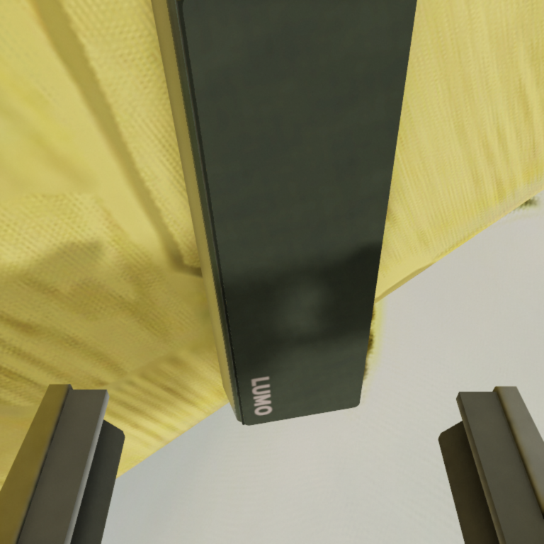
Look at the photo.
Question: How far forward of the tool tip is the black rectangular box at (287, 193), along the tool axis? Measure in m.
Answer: 0.040m

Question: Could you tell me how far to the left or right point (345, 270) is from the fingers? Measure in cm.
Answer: right: 2.0cm

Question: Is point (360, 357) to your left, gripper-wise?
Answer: no

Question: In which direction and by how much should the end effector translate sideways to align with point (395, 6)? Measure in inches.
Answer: right: 0.9in

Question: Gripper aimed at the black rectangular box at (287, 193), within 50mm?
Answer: yes

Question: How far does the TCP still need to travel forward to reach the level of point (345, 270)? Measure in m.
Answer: 0.043m

